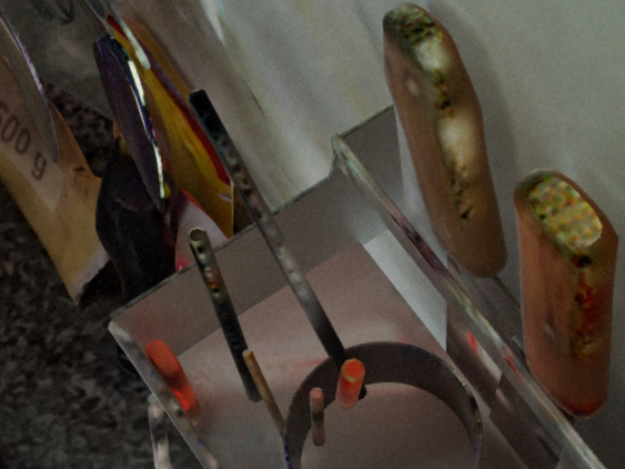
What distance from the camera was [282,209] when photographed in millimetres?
676

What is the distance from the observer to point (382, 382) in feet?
2.342

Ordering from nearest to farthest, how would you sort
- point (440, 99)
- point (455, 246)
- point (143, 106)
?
point (440, 99), point (455, 246), point (143, 106)

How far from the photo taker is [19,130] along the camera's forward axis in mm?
1237

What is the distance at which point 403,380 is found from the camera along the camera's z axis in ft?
2.328

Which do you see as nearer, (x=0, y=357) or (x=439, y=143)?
(x=439, y=143)

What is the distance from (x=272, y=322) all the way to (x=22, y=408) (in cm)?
49.5

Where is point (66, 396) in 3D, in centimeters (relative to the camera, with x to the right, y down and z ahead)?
(-16.7, 10.9, 118.4)

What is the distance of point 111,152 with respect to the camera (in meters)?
1.079

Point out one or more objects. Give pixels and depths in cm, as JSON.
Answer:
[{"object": "knife", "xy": [465, 206], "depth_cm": 59.3}, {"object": "utensil cup", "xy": [449, 383], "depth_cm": 68.5}, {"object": "long thin utensil", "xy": [264, 222], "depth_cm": 64.4}]

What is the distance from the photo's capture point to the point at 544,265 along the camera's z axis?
20.91 inches

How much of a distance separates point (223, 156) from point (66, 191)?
1.926 ft

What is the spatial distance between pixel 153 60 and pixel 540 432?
1.596ft

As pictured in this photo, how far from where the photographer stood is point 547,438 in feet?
2.113

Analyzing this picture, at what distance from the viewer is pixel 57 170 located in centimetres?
120.4

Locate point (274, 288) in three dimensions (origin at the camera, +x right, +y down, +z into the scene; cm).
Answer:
(-1.6, 2.2, 73.0)

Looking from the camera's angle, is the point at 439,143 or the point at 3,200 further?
the point at 3,200

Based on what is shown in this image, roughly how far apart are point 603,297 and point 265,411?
218 mm
